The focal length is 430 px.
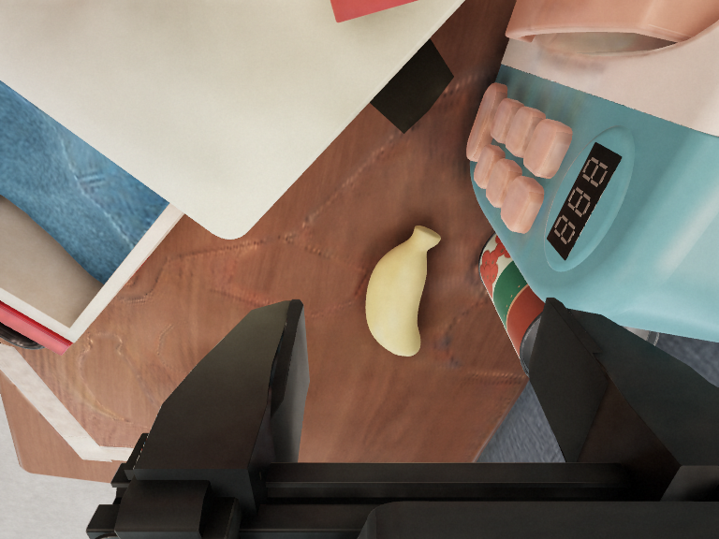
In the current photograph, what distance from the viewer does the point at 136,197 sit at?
19.6cm

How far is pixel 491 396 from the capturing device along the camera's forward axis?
0.34m

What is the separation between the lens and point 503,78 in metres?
0.20

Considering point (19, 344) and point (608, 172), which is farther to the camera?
point (19, 344)

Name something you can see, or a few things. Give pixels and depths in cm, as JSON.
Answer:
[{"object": "yellow toy banana", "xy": [397, 328], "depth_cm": 26.7}, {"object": "drawer", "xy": [51, 313], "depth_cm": 19.1}]

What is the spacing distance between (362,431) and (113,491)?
5.267ft

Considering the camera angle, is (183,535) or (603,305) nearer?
(183,535)

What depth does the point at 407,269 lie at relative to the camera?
24.8 centimetres

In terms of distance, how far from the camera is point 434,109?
0.23 m

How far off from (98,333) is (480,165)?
0.28 meters

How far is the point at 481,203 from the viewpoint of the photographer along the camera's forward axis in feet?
0.66

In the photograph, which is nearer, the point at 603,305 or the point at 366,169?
the point at 603,305

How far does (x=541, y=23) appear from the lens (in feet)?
0.44

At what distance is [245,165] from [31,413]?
1.121 ft

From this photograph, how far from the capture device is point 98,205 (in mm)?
200

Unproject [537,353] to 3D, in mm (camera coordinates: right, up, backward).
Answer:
(40, -19, -96)

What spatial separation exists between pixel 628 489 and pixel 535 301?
14.9cm

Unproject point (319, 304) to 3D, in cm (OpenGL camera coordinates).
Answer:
(-2.7, -2.4, -29.1)
